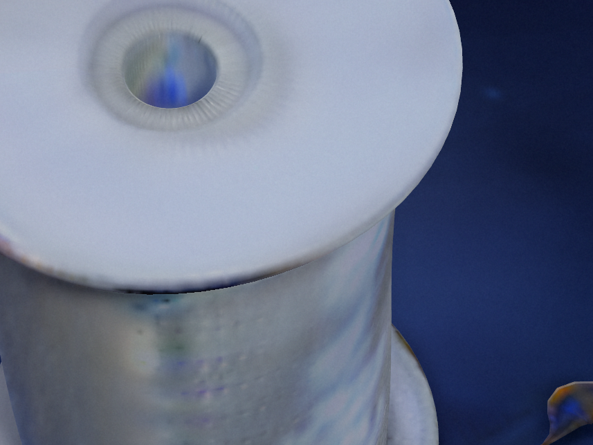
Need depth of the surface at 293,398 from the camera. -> 43.7 cm
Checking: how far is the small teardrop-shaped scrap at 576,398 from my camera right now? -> 51.2 cm
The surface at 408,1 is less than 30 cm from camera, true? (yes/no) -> no
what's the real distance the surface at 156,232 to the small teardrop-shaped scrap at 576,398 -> 14.9 cm
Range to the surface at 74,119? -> 40.6 cm
